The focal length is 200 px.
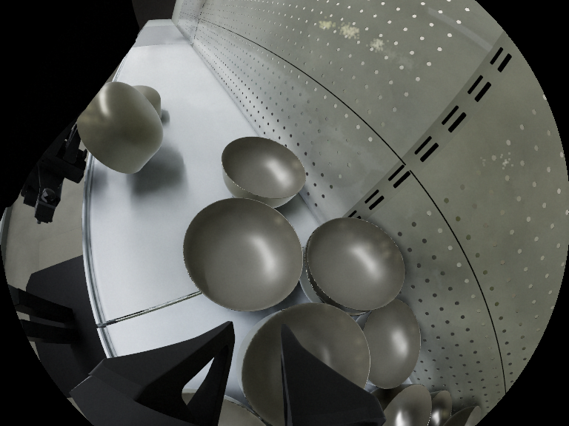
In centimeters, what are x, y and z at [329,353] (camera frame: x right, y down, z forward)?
(5.2, 16.5, 18.5)

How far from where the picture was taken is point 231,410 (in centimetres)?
11.4

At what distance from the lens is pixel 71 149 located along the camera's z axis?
5.01 inches

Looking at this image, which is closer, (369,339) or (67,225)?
(369,339)

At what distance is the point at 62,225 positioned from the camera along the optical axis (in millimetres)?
696

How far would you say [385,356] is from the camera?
20.9cm

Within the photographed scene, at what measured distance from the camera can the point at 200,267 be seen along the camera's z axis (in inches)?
7.57

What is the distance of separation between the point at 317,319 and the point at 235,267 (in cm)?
11.1

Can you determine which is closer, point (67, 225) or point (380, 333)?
point (380, 333)

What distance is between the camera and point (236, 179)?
289 millimetres

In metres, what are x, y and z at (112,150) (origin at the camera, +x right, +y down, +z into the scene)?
(-0.184, -0.067, 0.146)

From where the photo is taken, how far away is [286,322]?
19.0 centimetres

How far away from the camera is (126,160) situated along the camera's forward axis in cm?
16.9

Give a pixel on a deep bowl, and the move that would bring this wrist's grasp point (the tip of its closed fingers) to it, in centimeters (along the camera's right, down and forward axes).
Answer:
[118,126], offset (-15.4, -15.5, 4.1)

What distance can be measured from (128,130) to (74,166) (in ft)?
0.353

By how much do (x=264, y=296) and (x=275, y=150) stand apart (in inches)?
8.98

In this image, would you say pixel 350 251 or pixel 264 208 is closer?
pixel 264 208

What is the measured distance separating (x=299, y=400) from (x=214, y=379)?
63 millimetres
